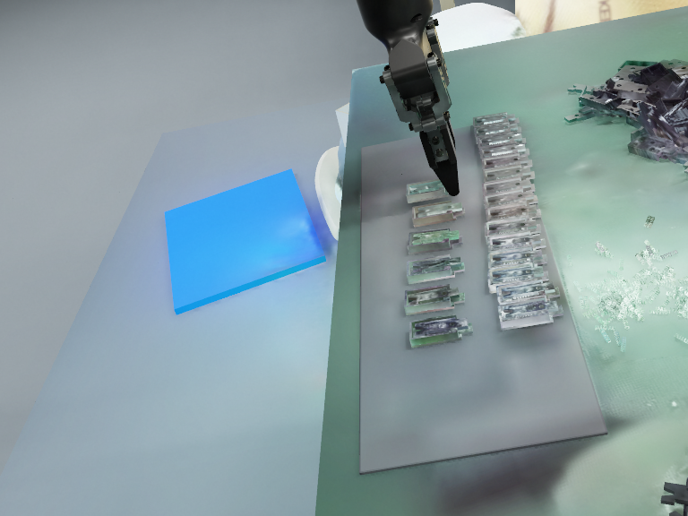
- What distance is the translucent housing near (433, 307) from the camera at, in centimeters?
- 60.2 cm.
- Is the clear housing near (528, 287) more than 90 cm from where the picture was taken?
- No.
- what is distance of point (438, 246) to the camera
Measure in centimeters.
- 65.8 cm.
